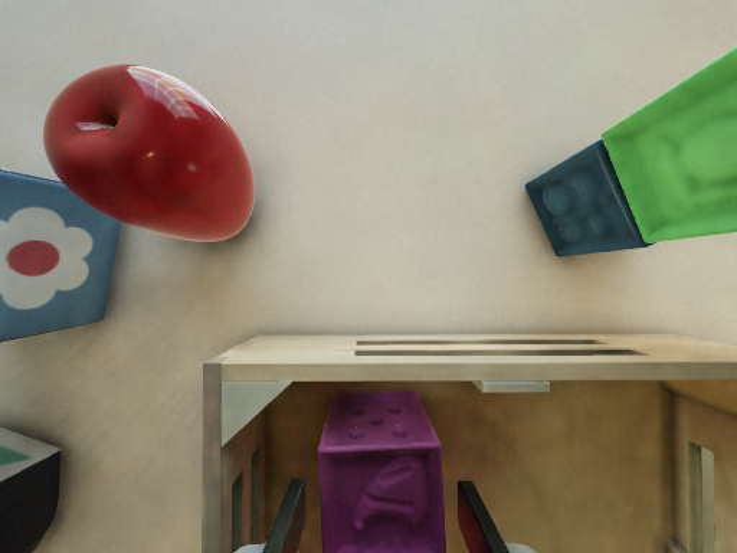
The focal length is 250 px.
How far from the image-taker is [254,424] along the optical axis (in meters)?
0.14

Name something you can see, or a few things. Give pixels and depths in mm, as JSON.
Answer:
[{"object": "purple block", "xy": [383, 496], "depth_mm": 107}, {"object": "red apple", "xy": [121, 133], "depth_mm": 92}, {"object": "blue block", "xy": [598, 206], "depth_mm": 128}]

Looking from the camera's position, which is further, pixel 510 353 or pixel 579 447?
pixel 579 447

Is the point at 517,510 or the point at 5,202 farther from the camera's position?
the point at 517,510

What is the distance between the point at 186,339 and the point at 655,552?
337 millimetres

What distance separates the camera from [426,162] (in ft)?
0.55

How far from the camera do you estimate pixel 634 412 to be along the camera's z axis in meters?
0.16

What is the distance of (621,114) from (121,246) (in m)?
0.35

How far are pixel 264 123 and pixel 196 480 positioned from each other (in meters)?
0.24

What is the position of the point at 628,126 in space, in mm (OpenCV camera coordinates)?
(106, -61, 100)

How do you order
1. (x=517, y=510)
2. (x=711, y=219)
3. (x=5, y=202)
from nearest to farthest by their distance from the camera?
(x=711, y=219), (x=5, y=202), (x=517, y=510)

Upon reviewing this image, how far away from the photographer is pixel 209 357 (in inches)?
6.49

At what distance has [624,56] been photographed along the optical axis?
168 millimetres

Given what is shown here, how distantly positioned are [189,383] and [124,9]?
257 mm

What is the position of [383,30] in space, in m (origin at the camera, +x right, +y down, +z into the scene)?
(0.010, -0.167, 0.167)

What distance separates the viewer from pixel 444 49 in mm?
167

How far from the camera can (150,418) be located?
0.540ft

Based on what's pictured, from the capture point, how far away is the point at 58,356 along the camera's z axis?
0.17m
